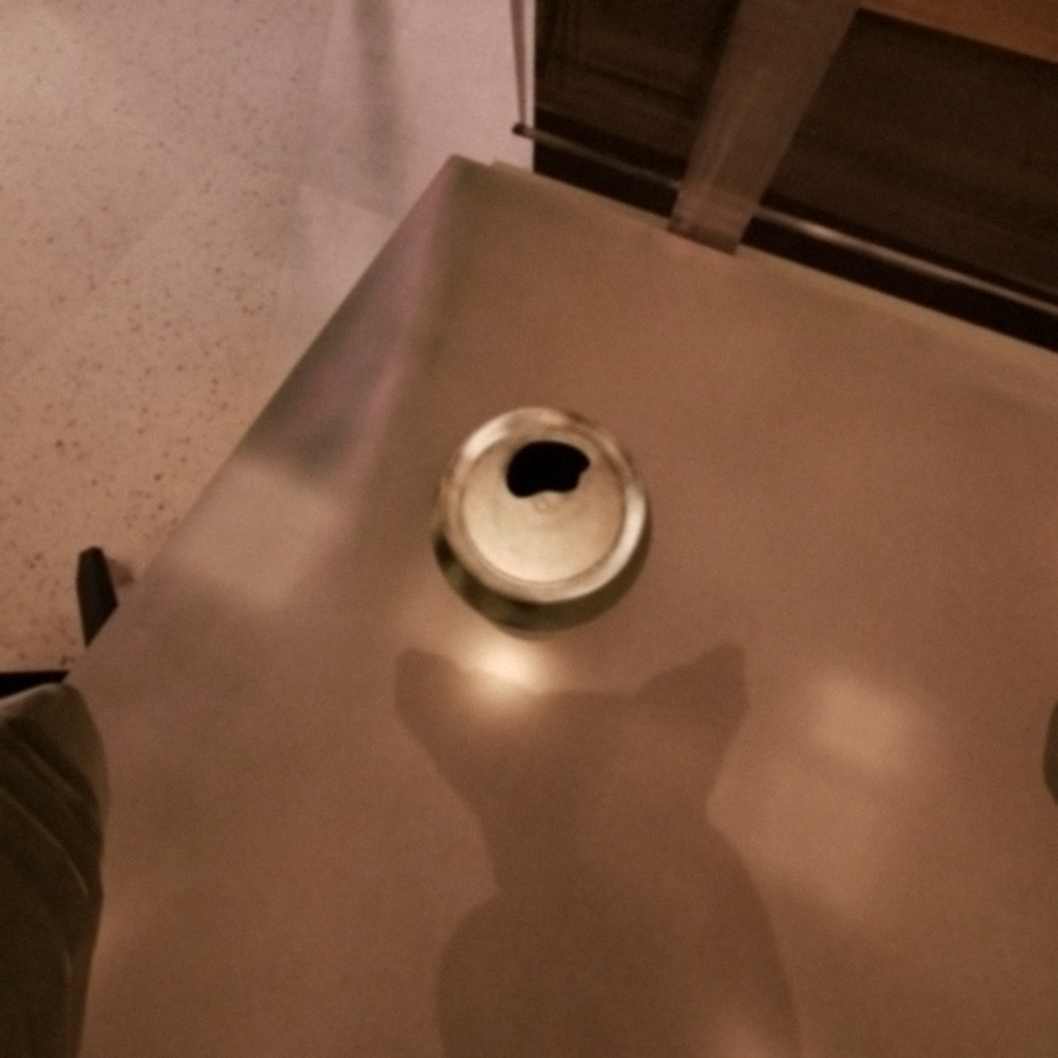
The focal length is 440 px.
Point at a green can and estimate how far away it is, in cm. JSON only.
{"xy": [547, 519], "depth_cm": 11.7}
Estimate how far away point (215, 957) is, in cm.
18.7
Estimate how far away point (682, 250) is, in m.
0.289
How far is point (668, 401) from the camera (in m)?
0.259
